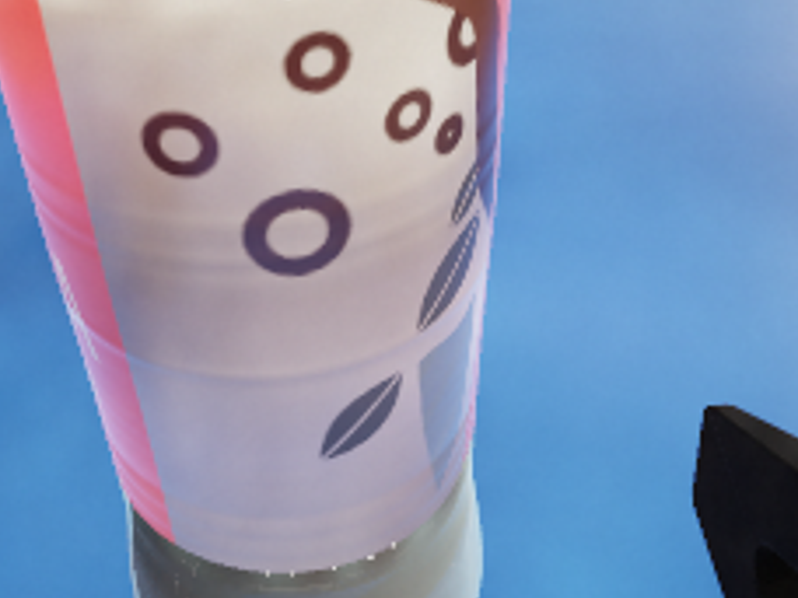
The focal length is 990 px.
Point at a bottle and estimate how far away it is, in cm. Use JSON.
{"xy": [267, 19], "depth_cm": 9.1}
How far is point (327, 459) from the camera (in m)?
0.127
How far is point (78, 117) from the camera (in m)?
0.102
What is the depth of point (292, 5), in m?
0.090
